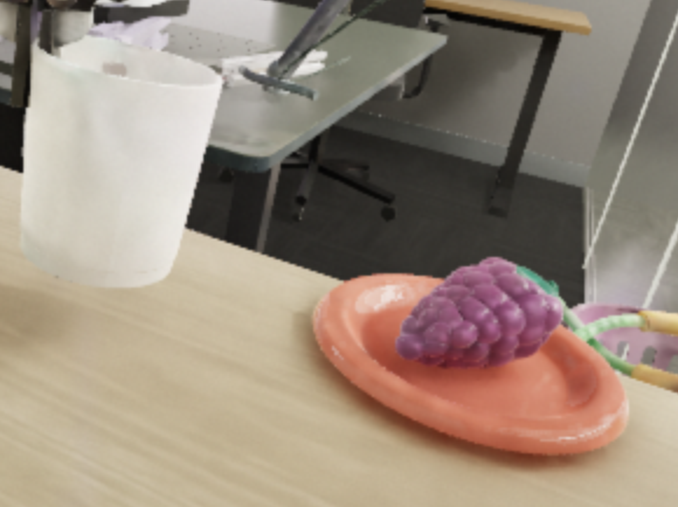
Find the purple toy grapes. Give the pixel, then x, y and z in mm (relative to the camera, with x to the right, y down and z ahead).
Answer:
[480, 314], at (56, 25, 344)

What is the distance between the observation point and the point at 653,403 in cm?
38.5

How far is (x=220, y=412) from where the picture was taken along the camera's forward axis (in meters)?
0.29

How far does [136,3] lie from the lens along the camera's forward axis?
2.557 ft

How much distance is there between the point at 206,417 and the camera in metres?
0.29

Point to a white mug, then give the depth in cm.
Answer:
[118, 124], 25.9 cm

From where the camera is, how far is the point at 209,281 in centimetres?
38.8

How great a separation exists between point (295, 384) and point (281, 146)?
371mm

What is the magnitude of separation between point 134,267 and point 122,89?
0.07 metres

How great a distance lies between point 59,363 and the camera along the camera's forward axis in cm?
29.3

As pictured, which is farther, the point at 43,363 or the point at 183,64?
the point at 183,64

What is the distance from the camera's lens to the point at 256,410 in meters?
0.30

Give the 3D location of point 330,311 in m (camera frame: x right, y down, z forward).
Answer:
(-0.006, 0.027, 0.363)

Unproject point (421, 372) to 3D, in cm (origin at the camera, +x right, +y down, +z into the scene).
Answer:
(3.3, 5.1, 35.1)

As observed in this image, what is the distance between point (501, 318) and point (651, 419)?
0.269ft

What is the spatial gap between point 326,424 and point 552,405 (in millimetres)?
105

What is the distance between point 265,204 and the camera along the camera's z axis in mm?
1746
